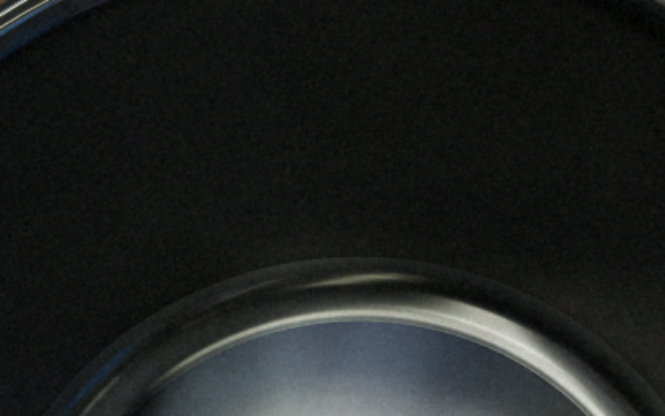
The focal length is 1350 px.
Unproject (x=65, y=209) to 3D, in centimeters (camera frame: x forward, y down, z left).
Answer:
(15.3, 0.0, 3.0)

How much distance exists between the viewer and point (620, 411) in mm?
175

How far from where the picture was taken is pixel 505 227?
171 mm

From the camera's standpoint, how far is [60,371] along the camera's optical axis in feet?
0.563

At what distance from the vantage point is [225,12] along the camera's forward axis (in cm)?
14.3

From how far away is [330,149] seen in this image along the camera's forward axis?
0.541 feet

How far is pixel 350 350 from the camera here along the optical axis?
0.183 m

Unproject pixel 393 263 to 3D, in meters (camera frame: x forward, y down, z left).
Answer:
(0.185, 0.008, -0.008)

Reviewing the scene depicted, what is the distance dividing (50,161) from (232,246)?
0.038m

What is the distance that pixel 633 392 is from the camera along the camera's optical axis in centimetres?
17.5

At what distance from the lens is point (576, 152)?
15.2cm
